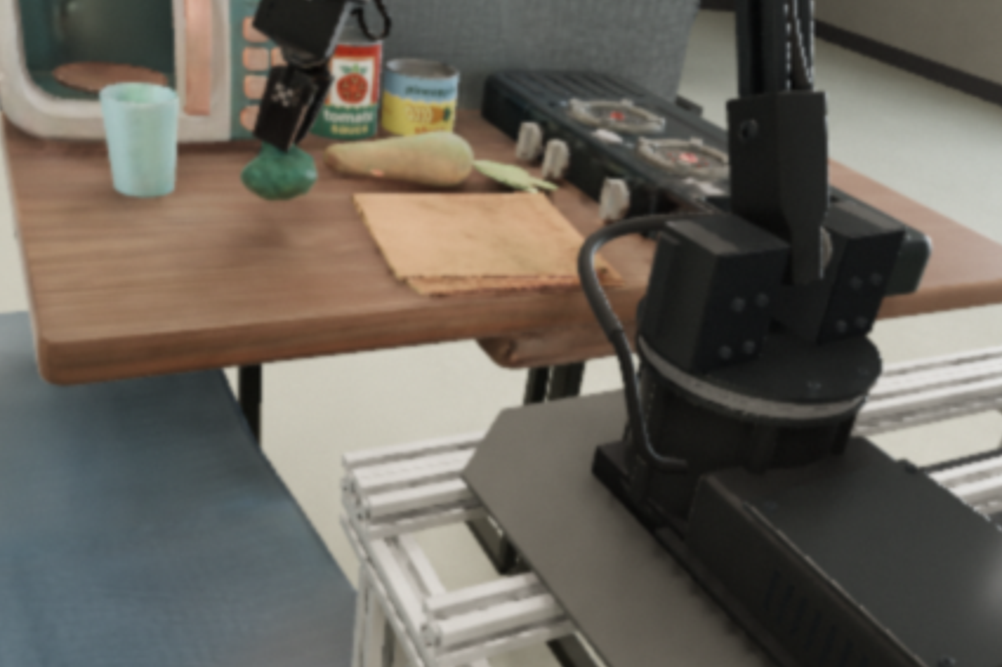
**What's the range from the camera to the pineapple can at column 420, row 109?**
88.5 cm.

**Longest visible extent of the cup at column 154, row 107?**
8.2 cm.

**What depth would a depth sensor at the camera report for the cup at column 154, row 107?**
65.5 cm.

**How broad is the green broccoli at column 269, row 170?**
3.9 cm.

